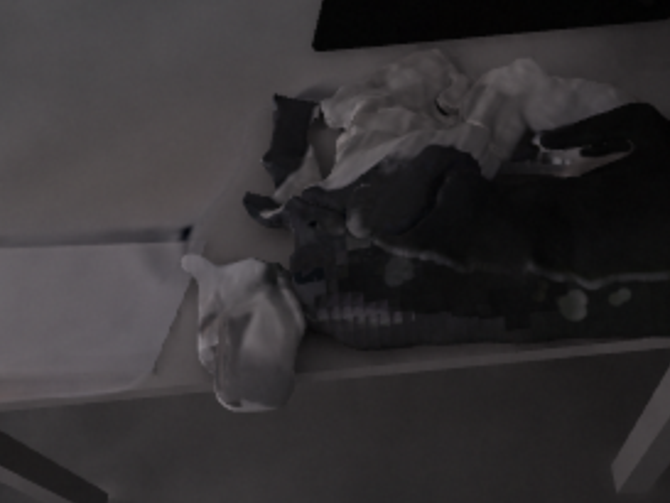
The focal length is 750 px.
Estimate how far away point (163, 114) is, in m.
0.954
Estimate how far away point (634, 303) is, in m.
0.695
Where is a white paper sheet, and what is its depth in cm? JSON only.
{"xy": [60, 317], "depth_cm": 83.0}
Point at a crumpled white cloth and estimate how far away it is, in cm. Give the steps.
Pixel: (256, 300)
Endpoints: (199, 337), (304, 318)
Size in the image = sqrt((304 - 199)**2 + (337 - 318)**2) = 107 px
Physical size ~ 10.6 cm
Distance = focal length * physical size / size in the image = 750 * 10.6 / 107 = 74.3 cm
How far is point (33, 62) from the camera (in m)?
1.046
